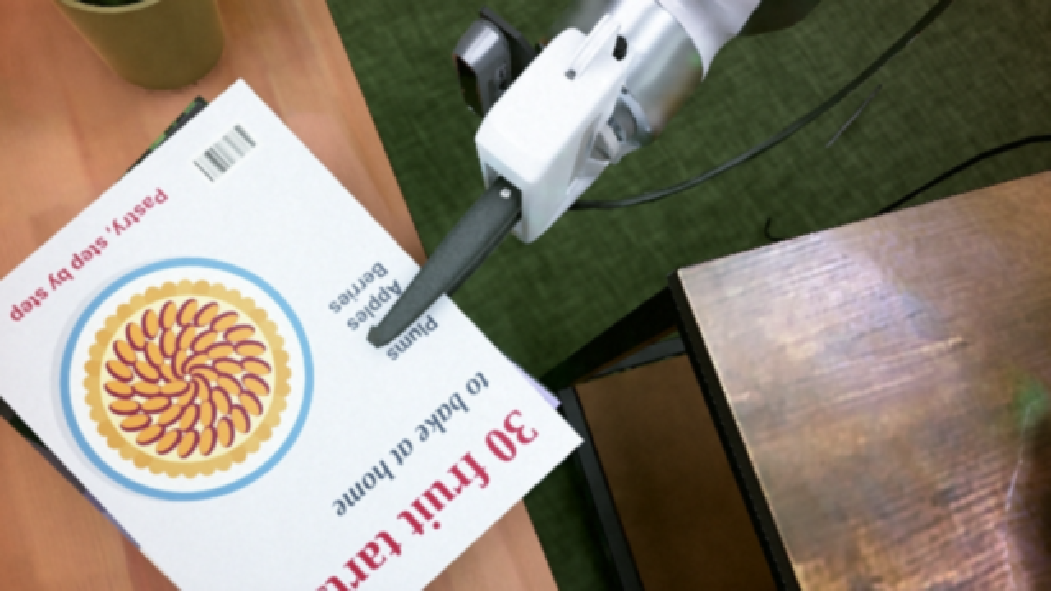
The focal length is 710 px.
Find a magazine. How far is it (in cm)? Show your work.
Pixel: (230, 434)
Endpoints: (91, 203), (438, 574)
Span in the image = √((438 − 91)² + (574 − 203)²) = 508 px
Actual span ≈ 28.0 cm
Distance = focal length × actual span / span in the image = 710 × 28.0 / 508 = 39.1 cm
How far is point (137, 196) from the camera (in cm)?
39.5
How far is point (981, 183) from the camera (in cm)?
117.3
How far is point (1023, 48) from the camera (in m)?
1.262
